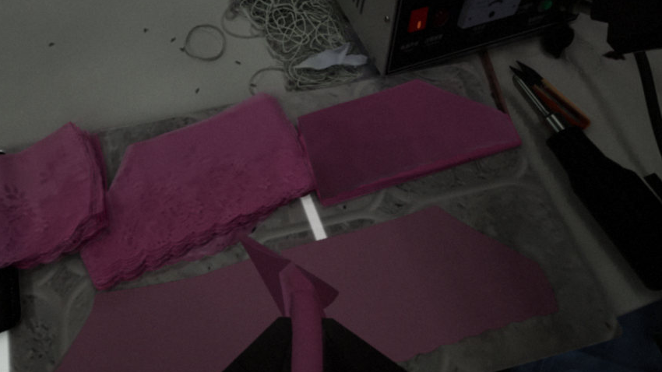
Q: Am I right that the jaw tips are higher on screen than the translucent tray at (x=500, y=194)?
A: No.
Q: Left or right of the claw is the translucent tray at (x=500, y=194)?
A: Confirmed: right.
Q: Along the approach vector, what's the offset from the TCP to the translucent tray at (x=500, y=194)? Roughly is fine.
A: About 0.22m, forward only.
